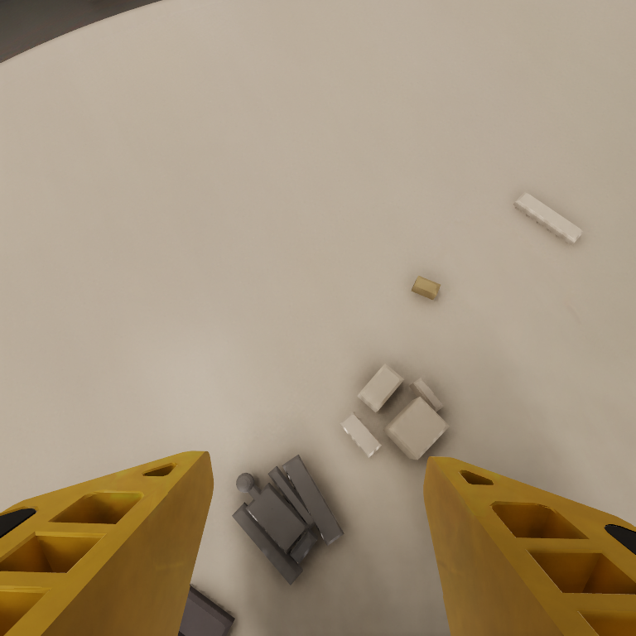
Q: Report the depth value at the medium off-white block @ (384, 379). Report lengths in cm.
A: Roughly 15.4 cm.
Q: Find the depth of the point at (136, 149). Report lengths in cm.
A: Roughly 21.1 cm.
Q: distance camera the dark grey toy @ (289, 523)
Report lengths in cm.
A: Roughly 14.3 cm.
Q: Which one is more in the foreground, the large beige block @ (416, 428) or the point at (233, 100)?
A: The large beige block @ (416, 428).
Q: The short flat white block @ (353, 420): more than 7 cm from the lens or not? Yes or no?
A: Yes.
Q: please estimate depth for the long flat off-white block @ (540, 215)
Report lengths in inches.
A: Roughly 7.3 in.
